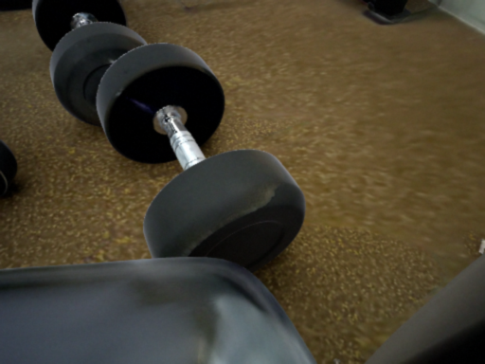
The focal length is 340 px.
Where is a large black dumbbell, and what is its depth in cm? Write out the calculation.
Position in the image: (152, 93)
Endpoints: (109, 67), (260, 268)
Span in pixels = √((260 - 109)² + (268 - 67)²) = 251 px
True span ≈ 29.5 cm
Depth = focal length · true span / span in pixels = 340 · 29.5 / 251 = 40.0 cm
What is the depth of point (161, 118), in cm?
44.8
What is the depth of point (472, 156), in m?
0.60
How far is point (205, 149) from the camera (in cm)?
54.5
